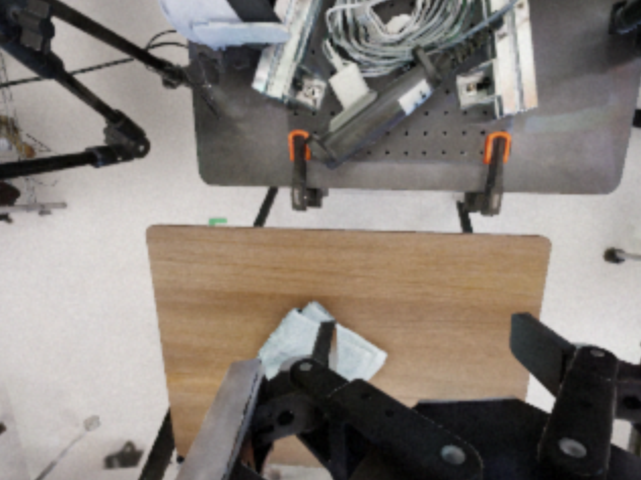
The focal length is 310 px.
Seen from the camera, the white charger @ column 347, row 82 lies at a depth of 15.7 in.
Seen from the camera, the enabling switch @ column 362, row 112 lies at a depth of 15.2 in.
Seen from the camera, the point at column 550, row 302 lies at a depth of 42.7 in.
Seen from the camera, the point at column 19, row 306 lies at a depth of 61.1 in.
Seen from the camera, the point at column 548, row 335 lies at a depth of 4.5 in.
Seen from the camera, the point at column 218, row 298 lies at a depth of 21.4 in.
